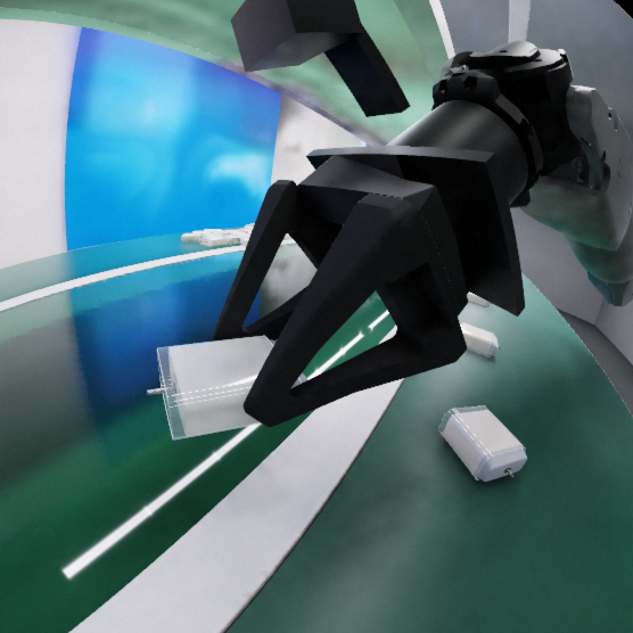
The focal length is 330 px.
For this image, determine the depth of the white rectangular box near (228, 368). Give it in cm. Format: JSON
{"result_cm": 11.5}
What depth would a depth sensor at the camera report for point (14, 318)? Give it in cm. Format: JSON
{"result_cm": 27.8}
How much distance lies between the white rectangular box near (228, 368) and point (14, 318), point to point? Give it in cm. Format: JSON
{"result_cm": 36.2}
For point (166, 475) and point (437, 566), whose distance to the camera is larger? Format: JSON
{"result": "point (166, 475)"}
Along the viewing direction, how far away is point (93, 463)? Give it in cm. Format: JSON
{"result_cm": 13.8}
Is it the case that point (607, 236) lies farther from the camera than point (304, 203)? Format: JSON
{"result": true}
